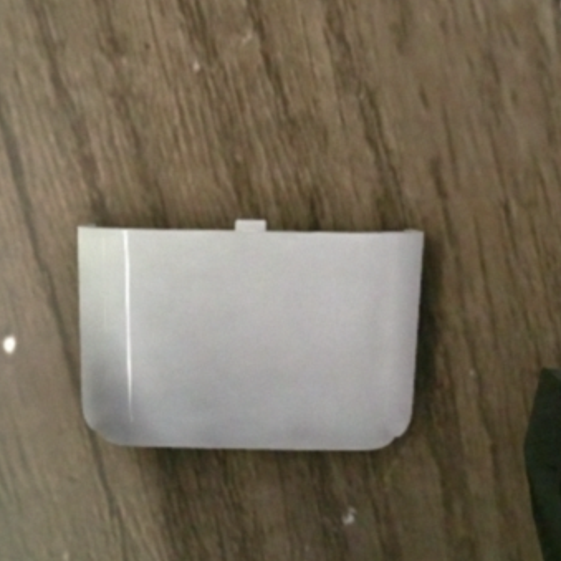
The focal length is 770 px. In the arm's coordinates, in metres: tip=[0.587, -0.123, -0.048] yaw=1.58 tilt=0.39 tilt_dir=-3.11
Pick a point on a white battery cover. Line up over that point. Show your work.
White battery cover: at (179, 341)
Where the gripper would land: (248, 374)
Offset right in the picture ≈ -0.011 m
Offset up in the picture ≈ 0.005 m
Picture right, in the arm's axes = (cos(yaw), sin(yaw)) = (cos(1.58), sin(1.58)) = (-0.009, 1.000)
Picture up, in the arm's axes = (-sin(yaw), cos(yaw)) = (-1.000, -0.009)
Move = offset right × picture right + offset up × picture up = -0.011 × (-0.009, 1.000) + 0.005 × (-1.000, -0.009) = (-0.005, -0.011) m
New position = tip + move = (0.587, -0.123) + (-0.005, -0.011) = (0.582, -0.134) m
Distance to move = √((-0.005)² + (-0.011)²) = 0.012 m
Already lined up (within 0.02 m)? 0.012 < 0.02, so yes
